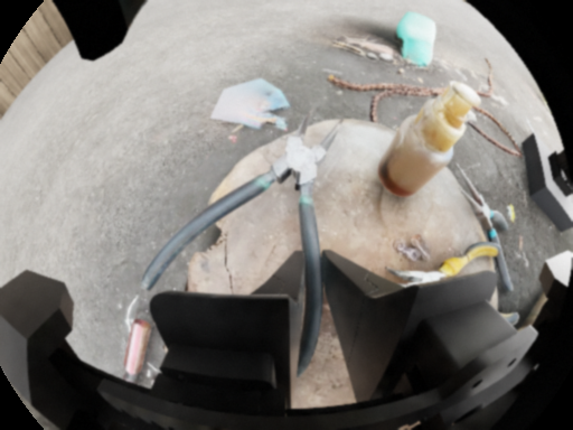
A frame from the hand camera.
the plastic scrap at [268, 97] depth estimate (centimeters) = 26
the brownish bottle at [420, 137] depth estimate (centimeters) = 11
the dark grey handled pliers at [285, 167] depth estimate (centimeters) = 12
